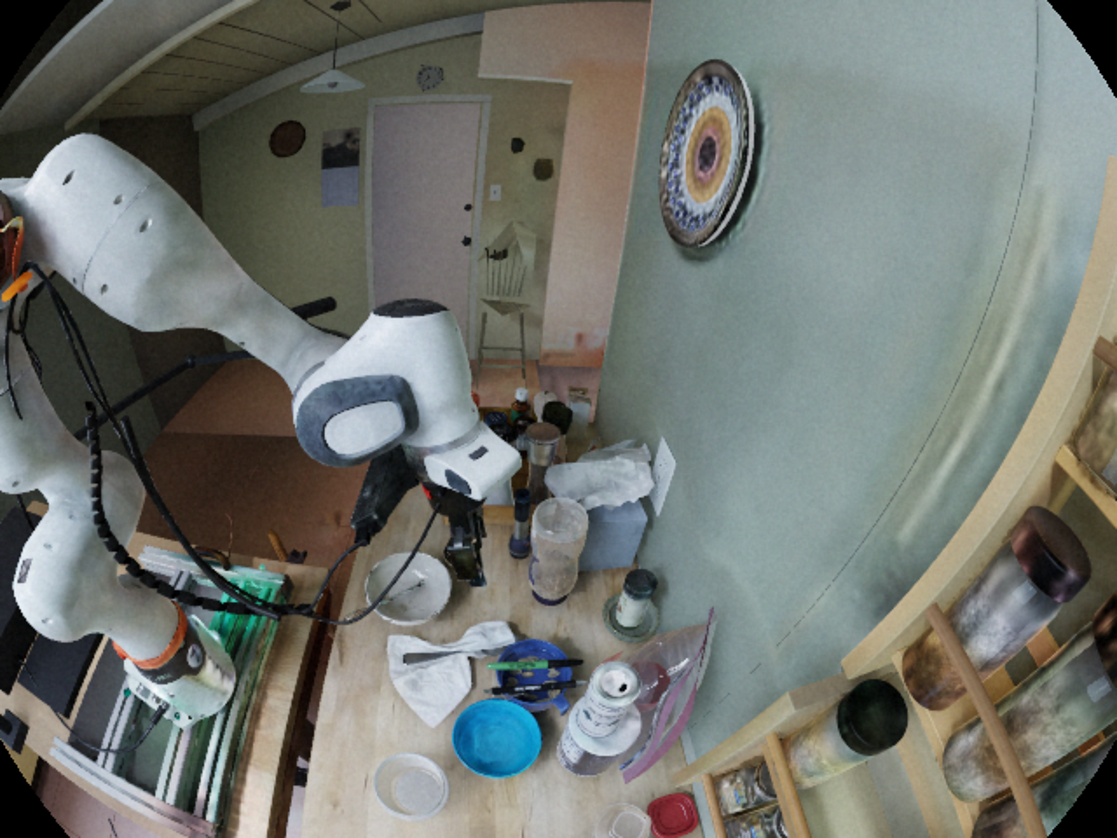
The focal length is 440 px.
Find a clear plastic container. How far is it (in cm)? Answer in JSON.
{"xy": [554, 543], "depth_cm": 60.1}
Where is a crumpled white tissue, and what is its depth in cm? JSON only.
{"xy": [592, 479], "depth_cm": 68.9}
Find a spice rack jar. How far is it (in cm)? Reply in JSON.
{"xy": [838, 741], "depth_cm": 17.3}
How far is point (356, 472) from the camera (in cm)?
221.6
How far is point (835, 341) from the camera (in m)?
0.318
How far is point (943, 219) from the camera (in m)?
0.191
